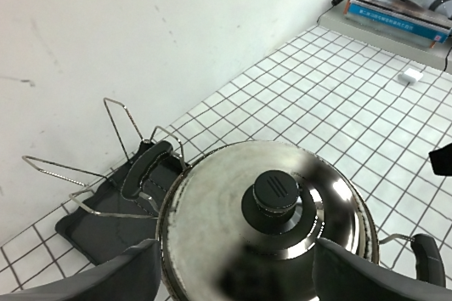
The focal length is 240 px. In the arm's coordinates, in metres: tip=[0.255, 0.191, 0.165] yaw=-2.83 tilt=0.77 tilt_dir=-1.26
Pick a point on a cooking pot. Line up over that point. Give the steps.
Cooking pot: pixel (134, 178)
Where the gripper would land: (235, 285)
Gap right in the image ≈ -0.104 m
Gap up in the image ≈ 0.103 m
Image right, in the arm's axes = (cos(yaw), sin(yaw)) = (cos(-2.83), sin(-2.83)) = (-0.952, -0.307)
Image up, in the arm's axes = (-sin(yaw), cos(yaw)) = (0.307, -0.952)
Move = gap right * image right + gap up * image up = -0.104 * (-0.952, -0.307) + 0.103 * (0.307, -0.952) = (0.131, -0.066) m
Goal = tip + move = (0.255, 0.191) + (0.131, -0.066) = (0.386, 0.125) m
Distance to move = sqrt(0.131^2 + (-0.066)^2) = 0.147 m
Lined up before moving (within 0.02 m)? 0.147 >= 0.02, so no
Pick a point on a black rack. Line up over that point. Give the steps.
Black rack: pixel (120, 225)
Where the gripper would land: (235, 285)
Gap right in the image ≈ -0.180 m
Gap up in the image ≈ 0.109 m
Image right, in the arm's axes = (cos(yaw), sin(yaw)) = (cos(-2.83), sin(-2.83)) = (-0.952, -0.307)
Image up, in the arm's axes = (-sin(yaw), cos(yaw)) = (0.307, -0.952)
Move = gap right * image right + gap up * image up = -0.180 * (-0.952, -0.307) + 0.109 * (0.307, -0.952) = (0.205, -0.049) m
Goal = tip + move = (0.255, 0.191) + (0.205, -0.049) = (0.460, 0.142) m
Distance to move = sqrt(0.205^2 + (-0.049)^2) = 0.211 m
Lined up before moving (within 0.02 m)? 0.211 >= 0.02, so no
